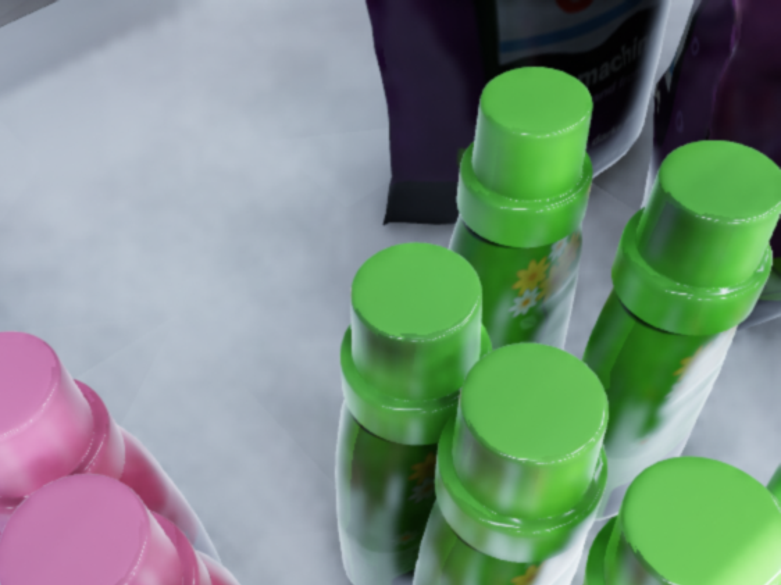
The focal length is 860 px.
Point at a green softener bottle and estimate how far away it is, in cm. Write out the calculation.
Position in the image: (509, 420)
Edges: (436, 497), (591, 526)
Size in pixels = √((591 − 436)² + (526 − 497)²) = 158 px
Actual size ≈ 3.9 cm
Distance = focal length × actual size ÷ size in pixels = 860 × 3.9 ÷ 158 = 21.2 cm
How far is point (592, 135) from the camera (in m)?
0.418
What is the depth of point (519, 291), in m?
0.297
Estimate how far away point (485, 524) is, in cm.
20.8
